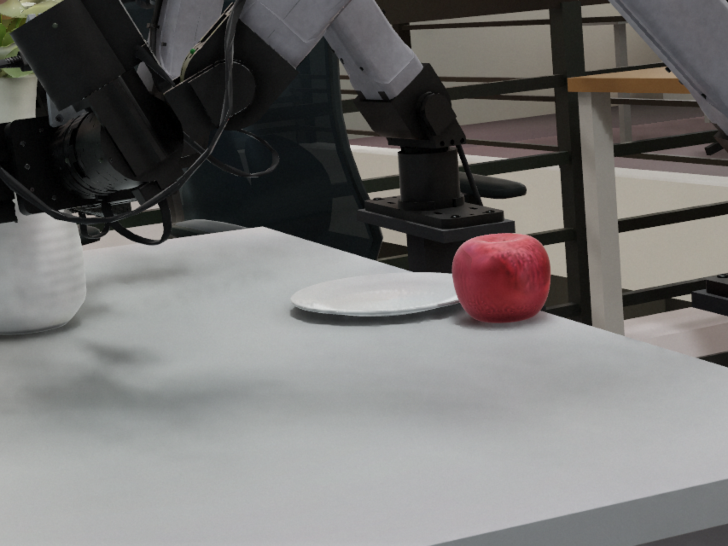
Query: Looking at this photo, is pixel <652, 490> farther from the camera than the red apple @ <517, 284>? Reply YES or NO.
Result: NO
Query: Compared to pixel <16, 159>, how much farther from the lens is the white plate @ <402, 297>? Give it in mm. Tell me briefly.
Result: Looks like 207 millimeters.
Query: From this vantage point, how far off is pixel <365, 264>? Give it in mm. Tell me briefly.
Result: Somewhere near 1504 millimeters.
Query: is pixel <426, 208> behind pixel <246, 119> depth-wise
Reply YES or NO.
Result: YES
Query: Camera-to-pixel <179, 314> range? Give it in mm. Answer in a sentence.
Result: Pixel <179, 314> sits about 1333 millimeters away.
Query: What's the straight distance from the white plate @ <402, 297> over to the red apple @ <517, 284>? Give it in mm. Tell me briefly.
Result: About 150 millimeters.
